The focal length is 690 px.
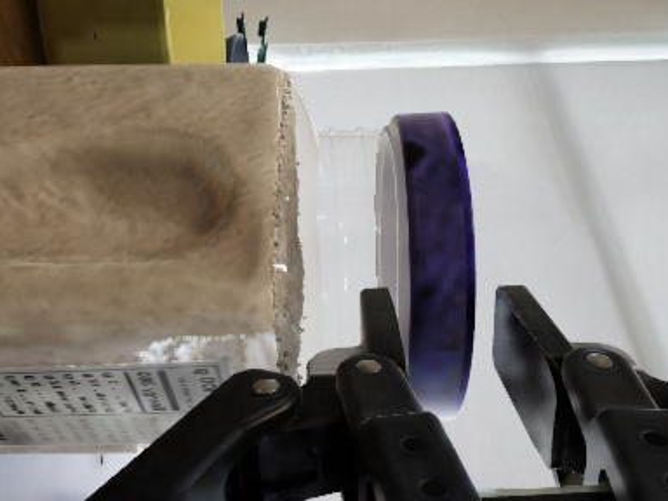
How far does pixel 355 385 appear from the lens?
0.116 meters

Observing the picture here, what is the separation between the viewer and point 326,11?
1852 mm

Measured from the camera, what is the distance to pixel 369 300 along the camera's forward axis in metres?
0.156

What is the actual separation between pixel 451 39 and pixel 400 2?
0.208m

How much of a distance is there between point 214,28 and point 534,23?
155.6 cm

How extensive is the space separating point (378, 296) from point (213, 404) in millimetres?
57

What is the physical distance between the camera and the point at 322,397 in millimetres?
123

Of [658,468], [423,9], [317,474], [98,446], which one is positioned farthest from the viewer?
[423,9]

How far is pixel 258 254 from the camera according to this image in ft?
0.557

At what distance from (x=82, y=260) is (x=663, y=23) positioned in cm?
195.9

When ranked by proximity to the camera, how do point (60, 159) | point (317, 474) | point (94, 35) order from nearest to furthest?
point (317, 474), point (60, 159), point (94, 35)

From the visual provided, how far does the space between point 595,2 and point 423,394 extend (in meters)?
1.949

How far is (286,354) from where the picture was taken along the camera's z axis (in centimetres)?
18.1

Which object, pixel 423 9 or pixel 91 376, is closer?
pixel 91 376

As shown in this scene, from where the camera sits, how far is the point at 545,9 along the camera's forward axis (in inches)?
72.62

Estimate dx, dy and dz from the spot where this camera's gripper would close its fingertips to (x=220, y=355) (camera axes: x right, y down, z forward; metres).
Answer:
(-0.055, 0.010, 0.008)

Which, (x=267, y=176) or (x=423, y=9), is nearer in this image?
(x=267, y=176)

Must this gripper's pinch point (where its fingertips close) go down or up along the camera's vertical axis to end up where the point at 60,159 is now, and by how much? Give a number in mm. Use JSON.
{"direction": "up", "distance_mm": 43}

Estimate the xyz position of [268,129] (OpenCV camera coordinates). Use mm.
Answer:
(-18, -34, 192)

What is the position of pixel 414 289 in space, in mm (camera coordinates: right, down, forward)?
(20, 10, 168)

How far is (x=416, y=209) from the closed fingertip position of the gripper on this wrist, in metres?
0.028

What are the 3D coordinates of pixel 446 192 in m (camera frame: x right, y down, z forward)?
(0.028, -0.014, 0.171)

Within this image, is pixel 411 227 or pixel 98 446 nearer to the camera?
pixel 411 227

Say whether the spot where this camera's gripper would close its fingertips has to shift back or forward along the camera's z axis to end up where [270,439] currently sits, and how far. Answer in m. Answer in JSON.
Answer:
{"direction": "back", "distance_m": 0.057}

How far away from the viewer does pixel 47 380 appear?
7.17 inches

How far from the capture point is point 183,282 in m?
0.167
